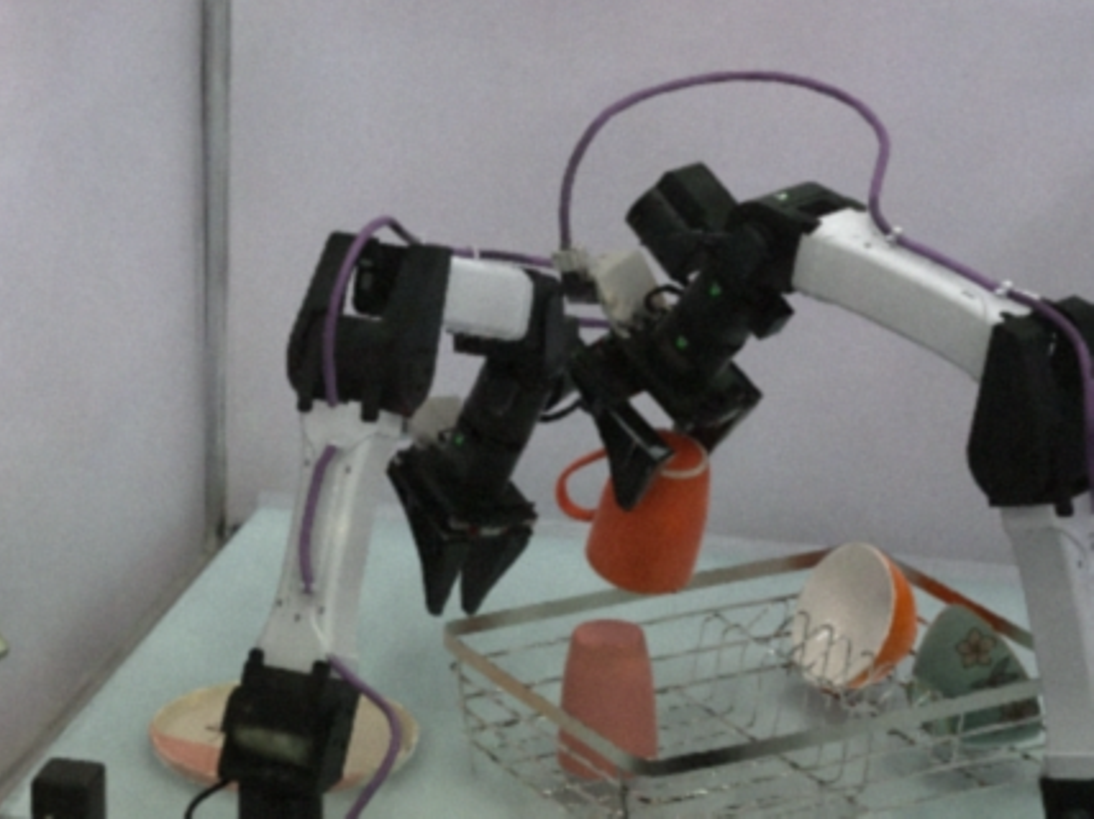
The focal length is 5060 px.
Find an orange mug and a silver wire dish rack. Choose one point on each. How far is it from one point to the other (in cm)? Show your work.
Orange mug: at (626, 559), depth ≈ 372.2 cm
Silver wire dish rack: at (1003, 694), depth ≈ 376.4 cm
Difference in the image plane ≈ 30.1 cm
Depth difference = 376.4 - 372.2 = 4.2 cm
Straight-line distance = √(difference in the image plane² + depth difference²) = √(30.1² + 4.2²) = 30.4 cm
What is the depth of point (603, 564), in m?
3.738
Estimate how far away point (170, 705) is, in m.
3.987
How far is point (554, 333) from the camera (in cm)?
387.4
